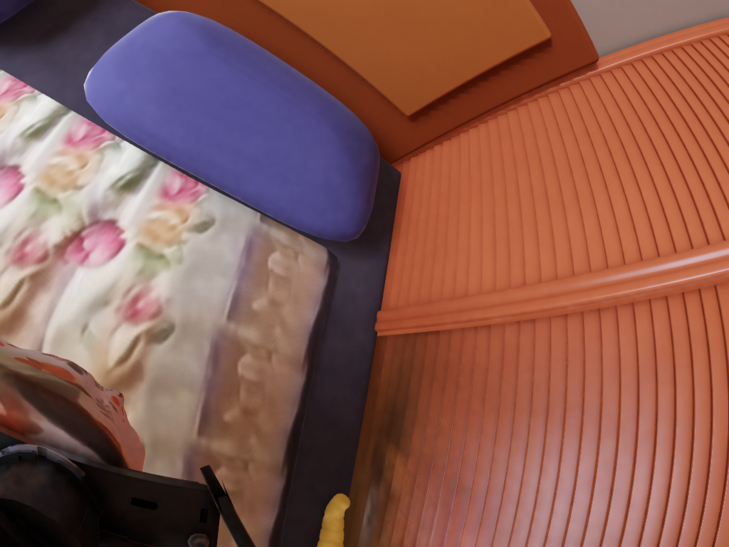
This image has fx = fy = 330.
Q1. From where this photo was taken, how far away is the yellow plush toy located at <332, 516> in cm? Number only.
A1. 44.1

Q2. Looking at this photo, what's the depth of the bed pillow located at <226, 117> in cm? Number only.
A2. 40.3

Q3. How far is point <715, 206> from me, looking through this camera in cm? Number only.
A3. 25.1

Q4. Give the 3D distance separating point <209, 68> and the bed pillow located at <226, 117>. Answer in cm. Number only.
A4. 9.0

